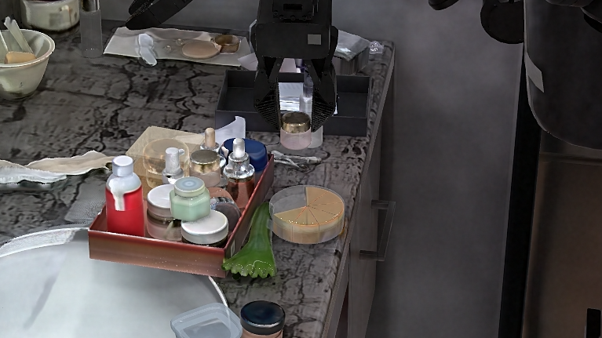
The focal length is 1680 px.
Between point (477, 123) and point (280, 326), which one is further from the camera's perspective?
point (477, 123)

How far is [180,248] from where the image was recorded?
1826mm

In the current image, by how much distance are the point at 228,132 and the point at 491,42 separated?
0.46 m

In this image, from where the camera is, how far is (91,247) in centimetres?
185.4

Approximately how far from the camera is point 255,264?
71.80 inches

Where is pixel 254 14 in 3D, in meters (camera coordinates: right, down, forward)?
(-0.065, -0.218, 2.366)

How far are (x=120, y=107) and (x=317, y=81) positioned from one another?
15.96 inches

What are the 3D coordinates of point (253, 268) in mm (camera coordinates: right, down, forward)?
(-51, 108, 1820)

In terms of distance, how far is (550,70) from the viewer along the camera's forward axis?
5.565ft

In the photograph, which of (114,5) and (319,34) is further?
(114,5)

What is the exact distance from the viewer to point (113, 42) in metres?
2.33

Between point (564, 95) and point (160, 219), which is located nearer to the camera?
point (564, 95)

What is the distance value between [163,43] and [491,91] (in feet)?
1.53

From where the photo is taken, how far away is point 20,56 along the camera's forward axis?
215.3 cm

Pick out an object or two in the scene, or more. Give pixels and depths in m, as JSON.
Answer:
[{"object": "white cup", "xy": [25, 81], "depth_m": 2.155}, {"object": "small green jar", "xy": [182, 212], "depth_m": 1.830}, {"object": "green plastic comb", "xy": [260, 240], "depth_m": 1.859}]

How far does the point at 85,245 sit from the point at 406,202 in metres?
0.68

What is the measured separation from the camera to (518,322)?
254.4cm

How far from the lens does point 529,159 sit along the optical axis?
240.0 cm
